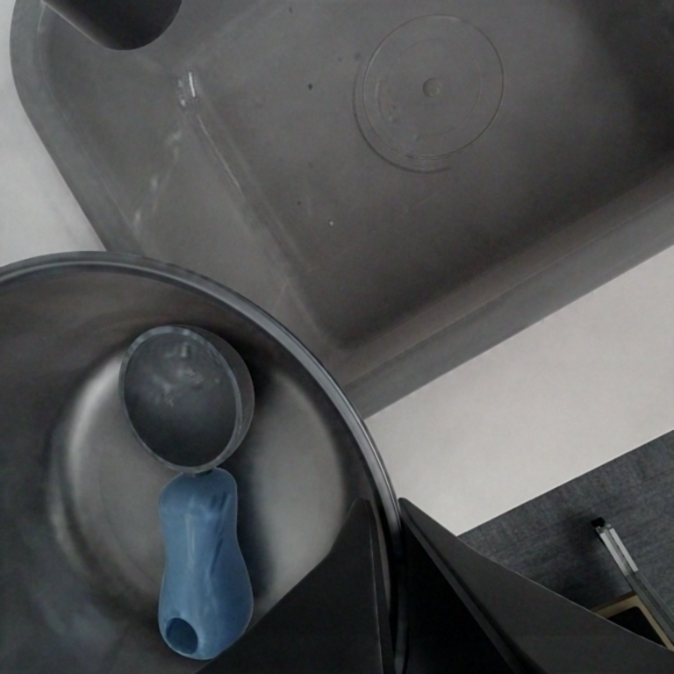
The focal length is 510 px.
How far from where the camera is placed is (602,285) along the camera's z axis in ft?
0.48

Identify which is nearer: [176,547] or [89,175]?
[176,547]

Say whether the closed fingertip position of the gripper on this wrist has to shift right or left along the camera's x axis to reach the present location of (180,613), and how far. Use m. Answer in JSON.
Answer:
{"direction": "left", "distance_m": 0.045}

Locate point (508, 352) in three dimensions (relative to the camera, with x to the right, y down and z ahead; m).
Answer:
(0.051, 0.005, 0.153)

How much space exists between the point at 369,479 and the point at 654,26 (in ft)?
0.71

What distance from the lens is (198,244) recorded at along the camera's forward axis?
191 mm

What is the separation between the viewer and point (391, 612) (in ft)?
0.28

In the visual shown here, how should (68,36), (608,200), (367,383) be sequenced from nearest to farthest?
1. (367,383)
2. (68,36)
3. (608,200)

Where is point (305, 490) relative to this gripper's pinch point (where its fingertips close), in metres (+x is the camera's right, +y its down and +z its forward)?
(-0.017, 0.004, 0.031)

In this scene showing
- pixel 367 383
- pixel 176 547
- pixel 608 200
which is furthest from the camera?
pixel 608 200

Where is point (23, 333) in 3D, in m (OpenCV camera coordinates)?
(-0.074, -0.001, 0.121)

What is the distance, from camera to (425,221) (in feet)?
0.71

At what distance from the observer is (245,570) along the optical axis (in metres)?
0.13

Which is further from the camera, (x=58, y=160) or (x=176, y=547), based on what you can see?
(x=58, y=160)

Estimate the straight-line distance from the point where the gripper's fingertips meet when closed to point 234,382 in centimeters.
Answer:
4.2

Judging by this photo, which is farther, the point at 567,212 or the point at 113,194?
the point at 567,212

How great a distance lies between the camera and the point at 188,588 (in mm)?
121

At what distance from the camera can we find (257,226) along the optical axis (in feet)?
0.75

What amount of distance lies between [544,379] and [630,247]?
0.04 metres

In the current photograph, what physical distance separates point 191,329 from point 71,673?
0.316ft

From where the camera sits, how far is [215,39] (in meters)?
0.22

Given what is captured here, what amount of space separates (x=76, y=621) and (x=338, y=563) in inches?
4.71

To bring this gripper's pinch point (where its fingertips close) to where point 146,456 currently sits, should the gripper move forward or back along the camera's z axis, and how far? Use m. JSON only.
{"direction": "forward", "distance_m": 0.041}

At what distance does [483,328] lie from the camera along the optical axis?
0.15m

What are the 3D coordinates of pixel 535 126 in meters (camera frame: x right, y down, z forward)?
(0.080, -0.085, 0.207)

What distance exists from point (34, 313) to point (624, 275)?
154mm

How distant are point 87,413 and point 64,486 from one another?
2.3cm
